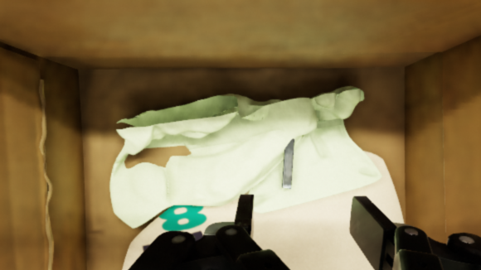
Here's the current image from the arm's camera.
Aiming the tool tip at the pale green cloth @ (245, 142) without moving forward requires 0.029 m left and 0.001 m up.
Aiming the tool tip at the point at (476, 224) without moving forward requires 0.147 m right and 0.045 m down.
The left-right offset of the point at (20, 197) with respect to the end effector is 0.189 m left.
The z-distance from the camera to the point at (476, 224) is 0.249 m.
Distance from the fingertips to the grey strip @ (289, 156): 0.142 m.
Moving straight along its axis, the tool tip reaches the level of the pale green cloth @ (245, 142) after 0.151 m.
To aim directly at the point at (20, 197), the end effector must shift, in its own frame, down.
